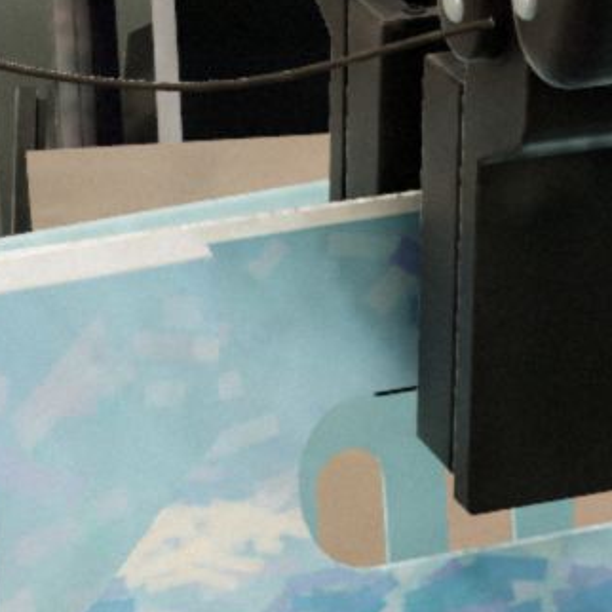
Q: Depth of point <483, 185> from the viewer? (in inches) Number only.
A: 14.1
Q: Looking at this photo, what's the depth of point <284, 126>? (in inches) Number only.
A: 68.1
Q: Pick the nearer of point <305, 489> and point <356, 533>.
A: point <305, 489>
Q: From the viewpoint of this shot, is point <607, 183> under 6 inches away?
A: No
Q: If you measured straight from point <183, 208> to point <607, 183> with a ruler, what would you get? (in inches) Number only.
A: 4.3
